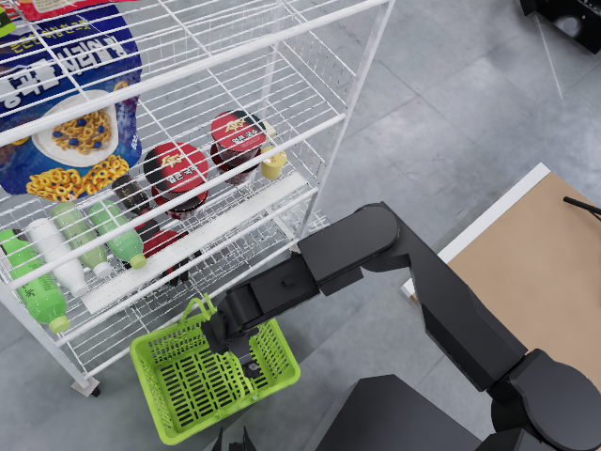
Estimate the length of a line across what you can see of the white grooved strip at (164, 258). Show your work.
True span ≈ 56.7 cm
Edges: (85, 306), (300, 177)
Apparent span = √((300 - 85)² + (306 - 177)²) = 251 px
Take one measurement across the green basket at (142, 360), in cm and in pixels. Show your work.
True span ≈ 26.3 cm
Edges: (183, 313), (235, 412)
Apparent span = √((235 - 183)² + (412 - 313)²) = 112 px
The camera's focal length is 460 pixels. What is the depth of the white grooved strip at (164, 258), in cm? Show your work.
Distance from the camera = focal length · true span / apparent span = 460 · 56.7 / 251 = 103.9 cm
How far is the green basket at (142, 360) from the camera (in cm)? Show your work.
Distance from the camera = focal length · true span / apparent span = 460 · 26.3 / 112 = 108.0 cm
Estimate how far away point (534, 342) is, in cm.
150.7
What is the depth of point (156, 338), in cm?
111.4
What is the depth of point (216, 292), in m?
1.266
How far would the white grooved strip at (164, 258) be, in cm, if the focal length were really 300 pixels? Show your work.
Distance from the camera = focal length · true span / apparent span = 300 · 56.7 / 251 = 67.8 cm
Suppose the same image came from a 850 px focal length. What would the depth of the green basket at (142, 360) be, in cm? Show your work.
Distance from the camera = focal length · true span / apparent span = 850 · 26.3 / 112 = 199.6 cm
